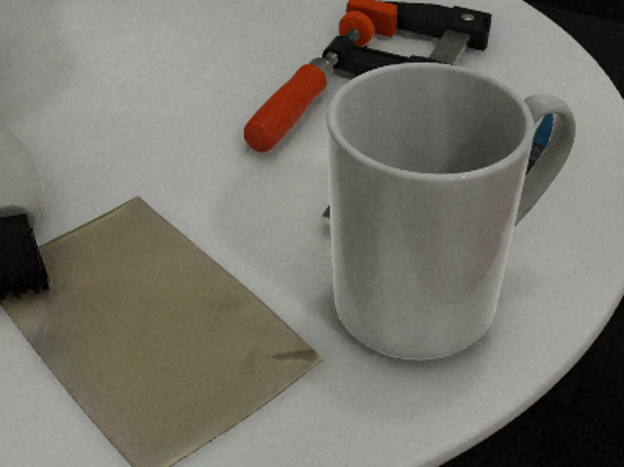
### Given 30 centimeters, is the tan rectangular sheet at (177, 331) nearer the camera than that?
Nope.

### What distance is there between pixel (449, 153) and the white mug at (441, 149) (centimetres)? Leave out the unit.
0.5

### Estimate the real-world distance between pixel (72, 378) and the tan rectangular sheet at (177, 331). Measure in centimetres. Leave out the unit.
5.7

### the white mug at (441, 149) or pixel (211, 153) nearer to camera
white mug at (441, 149)

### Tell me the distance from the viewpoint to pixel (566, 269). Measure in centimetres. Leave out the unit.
51.1

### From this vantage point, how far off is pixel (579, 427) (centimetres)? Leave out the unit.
132.5

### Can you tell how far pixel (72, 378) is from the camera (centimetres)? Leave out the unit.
45.8

